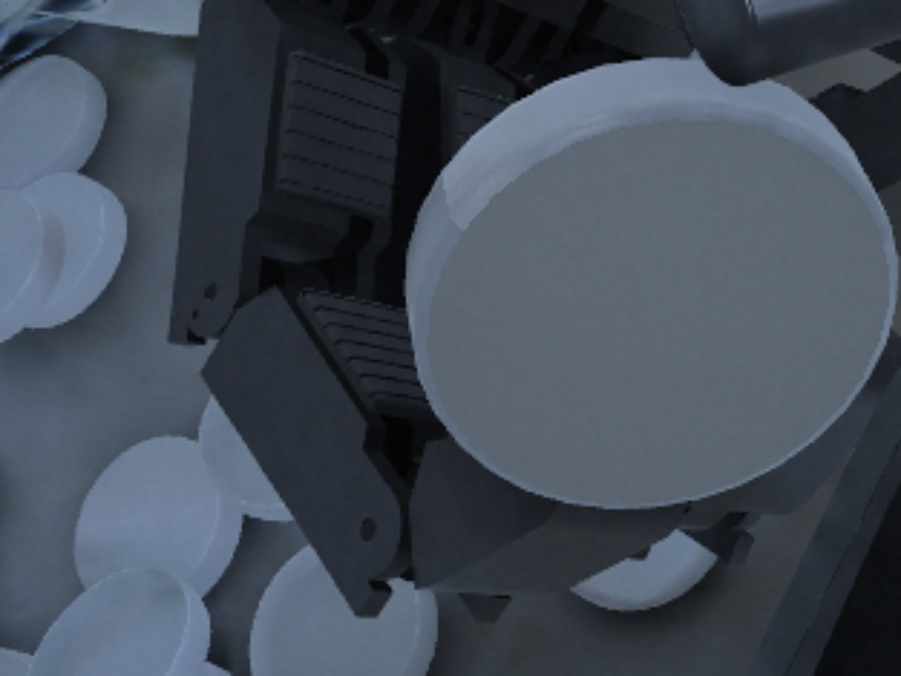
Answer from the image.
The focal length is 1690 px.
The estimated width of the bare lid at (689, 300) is 50 millimetres.
